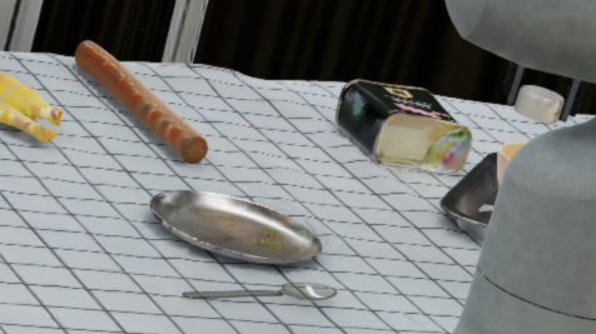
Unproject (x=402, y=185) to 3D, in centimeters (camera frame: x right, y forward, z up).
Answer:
(9.1, 249.8, -1.6)

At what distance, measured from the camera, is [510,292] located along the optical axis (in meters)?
1.816

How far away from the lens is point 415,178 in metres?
2.535

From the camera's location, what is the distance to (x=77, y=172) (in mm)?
2311

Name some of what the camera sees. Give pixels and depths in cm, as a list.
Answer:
- brown wooden rolling pin [128, 95]: 249.4 cm
- silver plate [229, 224]: 227.6 cm

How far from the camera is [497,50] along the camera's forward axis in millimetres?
1780

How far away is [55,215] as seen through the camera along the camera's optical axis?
2.193 metres

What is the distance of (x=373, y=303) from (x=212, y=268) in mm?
126

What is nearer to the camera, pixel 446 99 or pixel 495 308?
pixel 495 308

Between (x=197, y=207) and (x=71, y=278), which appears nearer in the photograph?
(x=71, y=278)

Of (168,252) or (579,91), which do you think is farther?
(579,91)

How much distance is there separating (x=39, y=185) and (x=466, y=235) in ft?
1.247

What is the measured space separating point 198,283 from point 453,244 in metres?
0.323

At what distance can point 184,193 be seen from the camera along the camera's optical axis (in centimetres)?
229.6

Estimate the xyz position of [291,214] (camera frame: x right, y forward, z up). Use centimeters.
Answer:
(-0.6, 234.1, -3.9)

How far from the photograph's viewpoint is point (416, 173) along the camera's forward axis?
255.2 cm

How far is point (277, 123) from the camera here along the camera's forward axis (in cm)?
259.6

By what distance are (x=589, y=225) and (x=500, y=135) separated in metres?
0.970
